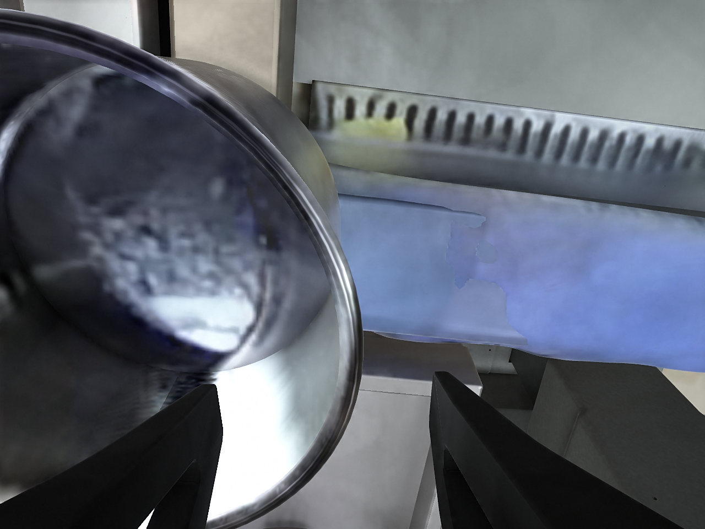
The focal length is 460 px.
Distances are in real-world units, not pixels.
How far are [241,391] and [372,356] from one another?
4.76 inches

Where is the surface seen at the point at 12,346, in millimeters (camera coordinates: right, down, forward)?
(-140, 34, 191)

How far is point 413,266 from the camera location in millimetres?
242

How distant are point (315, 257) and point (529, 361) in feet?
2.37

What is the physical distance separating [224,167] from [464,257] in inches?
4.97

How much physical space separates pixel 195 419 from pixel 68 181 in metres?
0.15

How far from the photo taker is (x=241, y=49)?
0.660ft

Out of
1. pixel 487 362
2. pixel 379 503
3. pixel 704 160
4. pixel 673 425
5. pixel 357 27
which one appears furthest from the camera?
pixel 487 362

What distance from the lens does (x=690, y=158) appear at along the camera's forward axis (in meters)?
0.28

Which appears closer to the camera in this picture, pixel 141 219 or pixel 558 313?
pixel 141 219

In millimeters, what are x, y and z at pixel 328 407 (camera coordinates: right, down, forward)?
(-7, 43, 138)

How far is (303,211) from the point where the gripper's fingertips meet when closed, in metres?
0.04

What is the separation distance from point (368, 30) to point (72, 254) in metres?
0.18

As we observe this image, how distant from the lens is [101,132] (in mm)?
182

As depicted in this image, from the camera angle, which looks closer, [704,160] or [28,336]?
[28,336]

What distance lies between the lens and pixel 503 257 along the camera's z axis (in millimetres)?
240

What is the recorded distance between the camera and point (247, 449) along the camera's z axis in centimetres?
17.5

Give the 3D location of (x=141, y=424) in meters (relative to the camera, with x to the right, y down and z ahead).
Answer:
(-0.033, 0.025, 0.072)

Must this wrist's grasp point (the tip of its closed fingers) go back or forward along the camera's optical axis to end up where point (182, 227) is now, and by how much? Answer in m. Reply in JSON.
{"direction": "forward", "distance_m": 0.103}

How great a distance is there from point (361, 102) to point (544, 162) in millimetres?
115

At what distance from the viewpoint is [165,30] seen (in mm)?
218

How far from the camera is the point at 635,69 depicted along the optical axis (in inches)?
10.12

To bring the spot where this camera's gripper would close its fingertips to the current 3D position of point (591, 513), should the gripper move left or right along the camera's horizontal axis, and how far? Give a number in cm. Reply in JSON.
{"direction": "right", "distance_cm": 2.9}

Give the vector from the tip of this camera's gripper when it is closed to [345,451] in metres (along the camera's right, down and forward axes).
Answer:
(0.000, 0.119, 0.271)

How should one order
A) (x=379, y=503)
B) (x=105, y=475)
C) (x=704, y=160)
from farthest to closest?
(x=379, y=503)
(x=704, y=160)
(x=105, y=475)

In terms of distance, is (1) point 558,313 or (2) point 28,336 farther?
(1) point 558,313

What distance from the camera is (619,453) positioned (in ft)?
1.74
